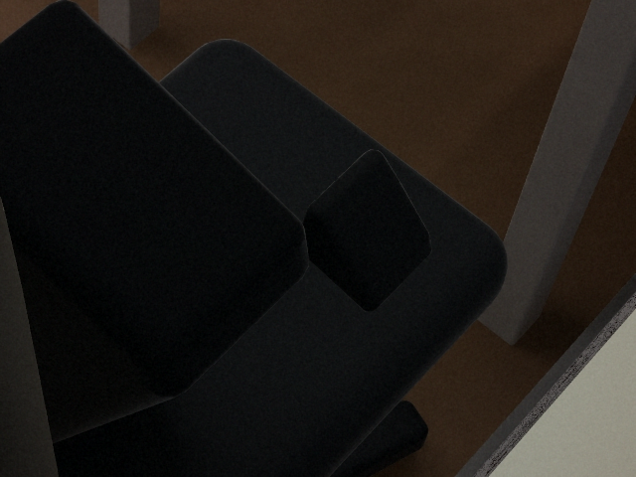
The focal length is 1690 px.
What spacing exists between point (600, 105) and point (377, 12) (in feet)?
1.81

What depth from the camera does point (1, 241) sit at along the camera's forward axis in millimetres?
492

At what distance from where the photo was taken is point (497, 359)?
1.57 metres

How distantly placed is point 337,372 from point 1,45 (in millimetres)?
339

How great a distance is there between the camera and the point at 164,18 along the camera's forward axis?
1.74 meters

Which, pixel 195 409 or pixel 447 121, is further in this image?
pixel 447 121

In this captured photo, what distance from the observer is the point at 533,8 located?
1.79 metres

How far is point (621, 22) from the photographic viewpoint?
1178 mm

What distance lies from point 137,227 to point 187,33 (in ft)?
3.40

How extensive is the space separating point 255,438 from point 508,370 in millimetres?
638

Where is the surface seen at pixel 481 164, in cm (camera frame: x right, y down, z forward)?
(16.3, -7.4, 168.4)

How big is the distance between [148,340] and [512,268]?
821 mm

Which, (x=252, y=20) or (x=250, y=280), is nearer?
(x=250, y=280)

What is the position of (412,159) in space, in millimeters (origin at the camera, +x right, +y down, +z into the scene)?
(94, -78, 1679)

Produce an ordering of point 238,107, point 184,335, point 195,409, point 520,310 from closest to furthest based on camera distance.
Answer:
1. point 184,335
2. point 195,409
3. point 238,107
4. point 520,310

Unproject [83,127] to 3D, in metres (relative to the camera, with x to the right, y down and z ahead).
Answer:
(-0.101, -0.048, 0.730)

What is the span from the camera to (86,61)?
2.434ft

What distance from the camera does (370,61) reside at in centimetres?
173.6

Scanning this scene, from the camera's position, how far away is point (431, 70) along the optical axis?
173.8 cm

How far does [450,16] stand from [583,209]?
1.375ft

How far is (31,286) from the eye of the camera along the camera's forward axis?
0.74 m

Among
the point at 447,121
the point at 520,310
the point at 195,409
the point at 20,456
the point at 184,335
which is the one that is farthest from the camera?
the point at 447,121
